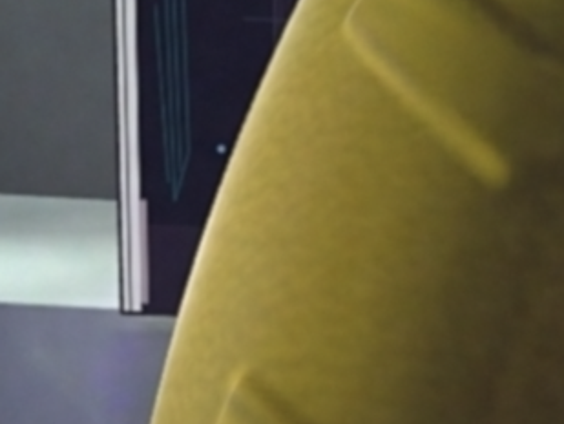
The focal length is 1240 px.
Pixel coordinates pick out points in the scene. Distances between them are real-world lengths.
point-to-point distance pixel [428, 101]–pixel [506, 212] - 0.8cm
pixel [391, 48] camera range - 7.4cm
pixel [378, 35] z distance from camera - 7.5cm
3D dist pixel [449, 373] to pixel [254, 267] - 1.5cm
pixel [407, 125] → pixel [391, 48] length - 0.5cm
pixel [449, 373] depth (from camera) - 6.8cm
